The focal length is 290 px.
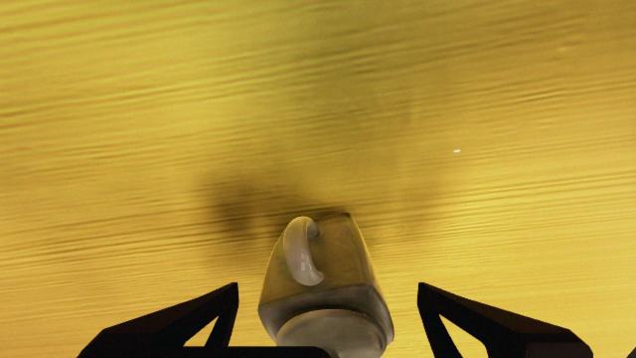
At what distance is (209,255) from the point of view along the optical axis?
20.7cm

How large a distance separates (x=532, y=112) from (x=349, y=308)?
0.136 metres

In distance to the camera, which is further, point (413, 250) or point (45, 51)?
point (413, 250)

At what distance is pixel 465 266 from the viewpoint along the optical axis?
0.213 metres

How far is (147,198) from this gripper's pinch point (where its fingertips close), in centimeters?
12.5

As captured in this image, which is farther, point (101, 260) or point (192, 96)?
point (101, 260)

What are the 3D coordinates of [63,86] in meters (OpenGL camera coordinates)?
(-0.126, 0.046, -0.141)

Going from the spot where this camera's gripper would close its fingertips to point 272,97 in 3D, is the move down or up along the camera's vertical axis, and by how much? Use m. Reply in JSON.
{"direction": "up", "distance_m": 0.104}

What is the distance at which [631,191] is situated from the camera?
0.578ft

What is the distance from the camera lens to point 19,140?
0.516ft

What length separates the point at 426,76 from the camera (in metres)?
0.139

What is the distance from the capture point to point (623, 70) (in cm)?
13.7

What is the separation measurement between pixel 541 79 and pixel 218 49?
156 mm

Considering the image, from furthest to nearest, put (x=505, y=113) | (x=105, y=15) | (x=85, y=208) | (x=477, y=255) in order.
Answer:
(x=477, y=255)
(x=85, y=208)
(x=505, y=113)
(x=105, y=15)

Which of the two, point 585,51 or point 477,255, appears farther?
point 477,255

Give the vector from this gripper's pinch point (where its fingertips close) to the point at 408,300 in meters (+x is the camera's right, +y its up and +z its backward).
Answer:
(0.070, -0.037, -0.077)

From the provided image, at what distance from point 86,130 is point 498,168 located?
0.231m

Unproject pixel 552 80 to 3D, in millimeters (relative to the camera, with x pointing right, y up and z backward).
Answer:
(115, 48, -140)

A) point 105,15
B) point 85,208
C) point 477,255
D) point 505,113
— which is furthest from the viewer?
point 477,255

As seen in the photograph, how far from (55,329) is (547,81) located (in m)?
0.414

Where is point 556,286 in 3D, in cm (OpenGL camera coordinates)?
(18.9, -8.5, -22.6)

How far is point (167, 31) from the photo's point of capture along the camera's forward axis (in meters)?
0.128

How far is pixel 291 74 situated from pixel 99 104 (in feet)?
0.329

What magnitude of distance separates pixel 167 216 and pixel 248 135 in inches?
3.28

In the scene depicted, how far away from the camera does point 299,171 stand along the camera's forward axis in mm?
168

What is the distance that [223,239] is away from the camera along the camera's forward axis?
198mm

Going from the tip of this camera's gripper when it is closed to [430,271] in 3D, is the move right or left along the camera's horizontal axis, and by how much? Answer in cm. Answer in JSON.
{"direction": "right", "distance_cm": 8.0}
